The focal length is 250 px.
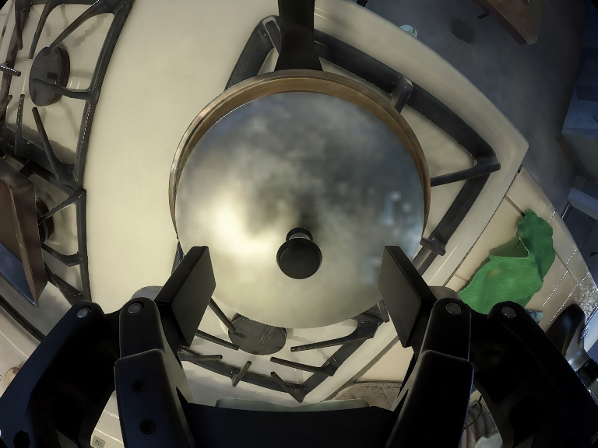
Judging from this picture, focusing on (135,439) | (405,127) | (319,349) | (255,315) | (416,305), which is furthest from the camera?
(319,349)

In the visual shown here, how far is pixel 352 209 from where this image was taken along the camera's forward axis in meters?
0.13

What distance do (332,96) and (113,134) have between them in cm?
22.8

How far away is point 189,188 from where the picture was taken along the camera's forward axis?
5.27 inches

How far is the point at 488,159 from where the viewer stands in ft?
0.64

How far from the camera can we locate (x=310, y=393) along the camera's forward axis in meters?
0.39

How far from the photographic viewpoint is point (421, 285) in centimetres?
7.1

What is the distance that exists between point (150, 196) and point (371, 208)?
219 millimetres

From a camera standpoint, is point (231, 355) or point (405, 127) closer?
point (405, 127)

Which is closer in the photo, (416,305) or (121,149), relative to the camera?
(416,305)

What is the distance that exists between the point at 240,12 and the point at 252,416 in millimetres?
253

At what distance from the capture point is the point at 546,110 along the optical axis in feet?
3.05

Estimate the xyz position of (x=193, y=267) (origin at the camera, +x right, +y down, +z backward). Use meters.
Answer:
(-0.037, 0.016, -0.083)

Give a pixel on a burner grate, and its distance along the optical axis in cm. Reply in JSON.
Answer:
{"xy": [61, 172], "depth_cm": 19.2}

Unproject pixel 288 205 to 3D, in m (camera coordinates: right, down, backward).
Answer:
(-0.005, -0.009, -0.128)

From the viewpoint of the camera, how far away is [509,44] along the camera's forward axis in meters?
0.80

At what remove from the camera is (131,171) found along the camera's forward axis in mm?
220

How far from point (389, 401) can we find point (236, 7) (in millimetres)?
605
